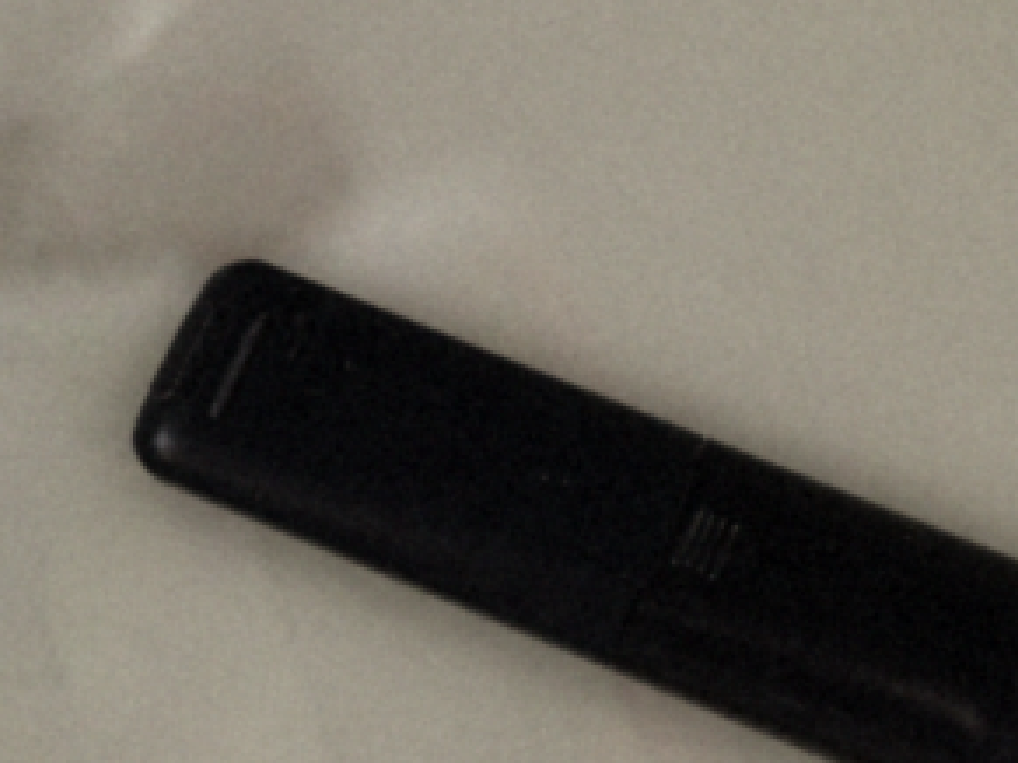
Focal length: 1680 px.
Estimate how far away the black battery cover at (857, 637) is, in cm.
24.1
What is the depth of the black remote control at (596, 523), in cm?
24.8
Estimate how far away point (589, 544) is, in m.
0.239
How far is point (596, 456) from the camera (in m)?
0.243
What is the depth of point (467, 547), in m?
0.242
